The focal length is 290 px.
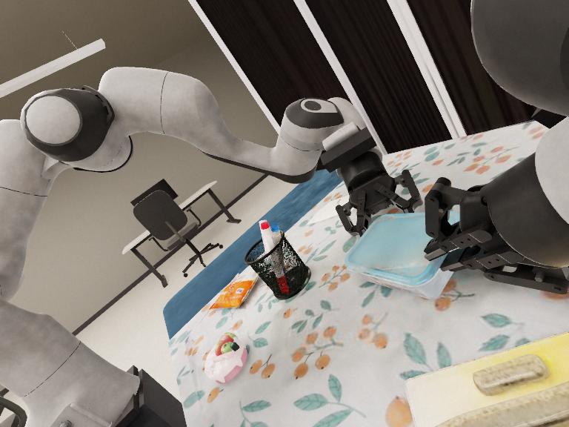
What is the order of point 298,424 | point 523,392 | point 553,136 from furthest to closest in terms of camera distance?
1. point 298,424
2. point 523,392
3. point 553,136

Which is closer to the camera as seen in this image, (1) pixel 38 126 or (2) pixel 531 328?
(2) pixel 531 328

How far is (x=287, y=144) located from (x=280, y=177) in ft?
0.274

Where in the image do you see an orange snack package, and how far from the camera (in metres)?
[235, 293], 0.623 metres

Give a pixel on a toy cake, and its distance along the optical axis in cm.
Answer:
(226, 360), 43.2 cm

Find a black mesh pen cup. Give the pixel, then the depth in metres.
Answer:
(296, 287), 0.522 metres

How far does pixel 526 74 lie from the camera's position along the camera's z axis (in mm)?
89

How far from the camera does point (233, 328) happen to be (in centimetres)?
55.8

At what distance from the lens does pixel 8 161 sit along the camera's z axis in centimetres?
44.3

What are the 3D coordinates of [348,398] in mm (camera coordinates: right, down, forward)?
(67, 193, 303)

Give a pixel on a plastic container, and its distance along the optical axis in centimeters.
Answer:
[441, 277], 33.1 centimeters

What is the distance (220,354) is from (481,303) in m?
0.359

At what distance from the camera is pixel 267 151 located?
629mm

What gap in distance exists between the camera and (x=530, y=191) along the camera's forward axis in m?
0.173

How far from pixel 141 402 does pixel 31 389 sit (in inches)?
6.88

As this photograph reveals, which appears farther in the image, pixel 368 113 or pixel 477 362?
pixel 368 113

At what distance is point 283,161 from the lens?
598 millimetres

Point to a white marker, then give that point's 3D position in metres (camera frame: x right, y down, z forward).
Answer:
(270,242), at (-0.025, 0.050, 0.493)

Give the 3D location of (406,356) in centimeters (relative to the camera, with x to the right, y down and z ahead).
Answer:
(12.7, 14.9, 30.3)

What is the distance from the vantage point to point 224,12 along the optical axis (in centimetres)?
125.9

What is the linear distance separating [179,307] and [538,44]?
89.9 centimetres

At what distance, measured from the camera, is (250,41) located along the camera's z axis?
1.297 m
